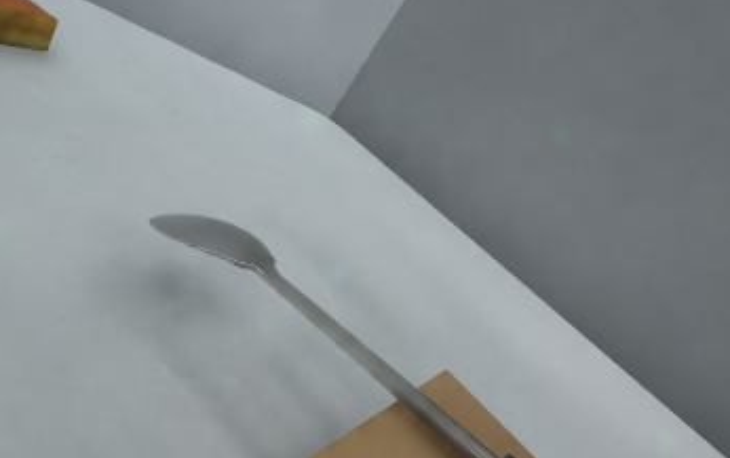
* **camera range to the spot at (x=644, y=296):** 0.38 m
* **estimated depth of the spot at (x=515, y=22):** 0.45 m
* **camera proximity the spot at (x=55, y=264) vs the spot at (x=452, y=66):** The spot at (x=55, y=264)
